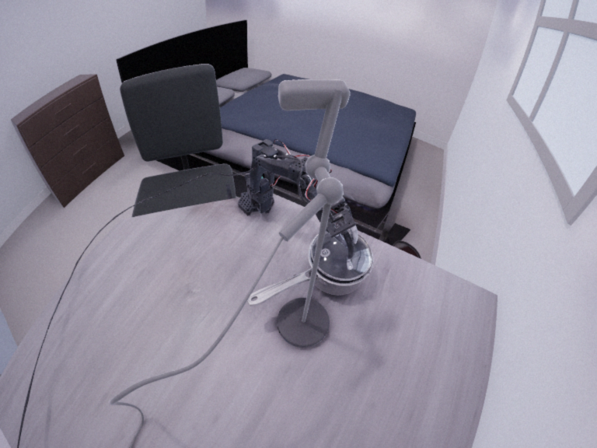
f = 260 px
camera to the saucepan at pixel <281, 286> distance pls
Give it in mm. Reply in plain English.

Its depth is about 527 mm.

Where along the depth axis is the spot at pixel <347, 429>, counting from the camera in mm? Reply in plain English.

Close to 420 mm.

In this image, is the spot at pixel <357, 106> over 5000 mm away from the camera?

no

How far off is the spot at pixel <394, 366> from whoever took this picture in mm? Reply in plain English.

I'd say 511 mm.

I want to know how far the spot at pixel <92, 394> is from the camera. Give it in mm. Reply in plain English.

Roughly 392 mm.

For this image, is the camera closer to the spot at pixel <343, 89> or not, when compared with the spot at pixel <268, 337>?

yes

Judging from the image, how far is the saucepan at pixel <281, 286> from the spot at pixel <347, 429> in mm? Reply in plain English.

About 340 mm apart.

